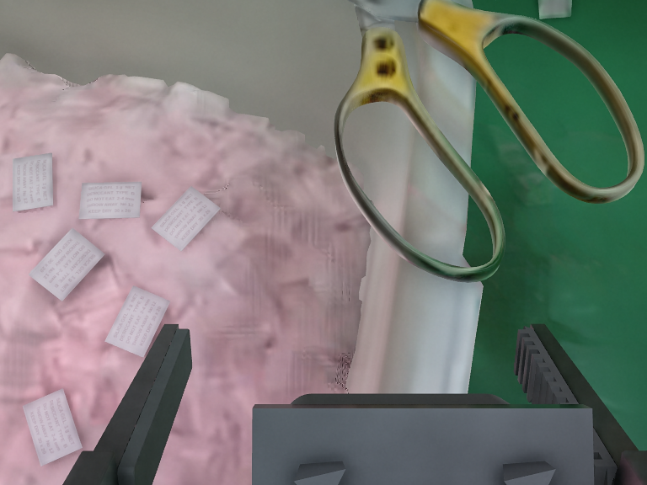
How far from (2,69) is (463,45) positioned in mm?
275

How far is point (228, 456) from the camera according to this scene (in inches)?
13.52

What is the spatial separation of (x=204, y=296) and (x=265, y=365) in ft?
0.160

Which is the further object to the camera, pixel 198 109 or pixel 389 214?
pixel 198 109

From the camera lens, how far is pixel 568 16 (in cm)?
65.5

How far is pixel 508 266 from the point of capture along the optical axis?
572 millimetres

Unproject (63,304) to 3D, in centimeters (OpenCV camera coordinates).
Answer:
(-12.7, 3.0, 33.7)

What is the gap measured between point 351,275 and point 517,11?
39.7 centimetres

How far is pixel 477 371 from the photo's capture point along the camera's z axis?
0.543m

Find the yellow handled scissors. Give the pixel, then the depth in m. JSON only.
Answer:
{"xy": [376, 70], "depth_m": 0.262}

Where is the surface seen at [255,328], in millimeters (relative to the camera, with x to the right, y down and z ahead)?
(-35, 45, 359)

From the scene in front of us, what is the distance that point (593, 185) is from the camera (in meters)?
0.597

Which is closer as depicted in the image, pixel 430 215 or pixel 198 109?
pixel 430 215

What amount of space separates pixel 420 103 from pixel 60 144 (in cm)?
20.4

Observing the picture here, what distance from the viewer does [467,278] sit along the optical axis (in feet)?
0.755

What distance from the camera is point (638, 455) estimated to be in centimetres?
11.9

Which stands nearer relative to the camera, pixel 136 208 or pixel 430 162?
pixel 430 162

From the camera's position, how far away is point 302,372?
0.366m
